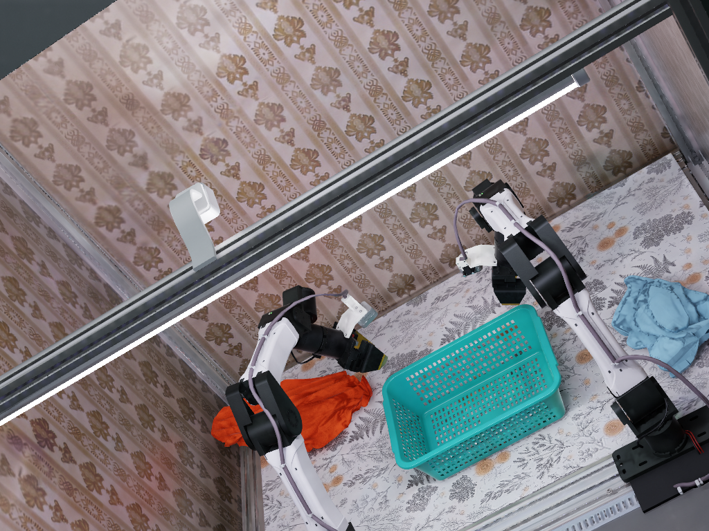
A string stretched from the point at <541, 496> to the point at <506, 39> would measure 93 cm.
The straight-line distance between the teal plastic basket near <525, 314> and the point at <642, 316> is 23 cm.
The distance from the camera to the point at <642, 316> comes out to 227 cm.
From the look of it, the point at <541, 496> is 215 cm from the camera.
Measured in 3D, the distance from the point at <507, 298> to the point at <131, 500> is 81 cm.
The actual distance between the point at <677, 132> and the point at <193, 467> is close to 126 cm.
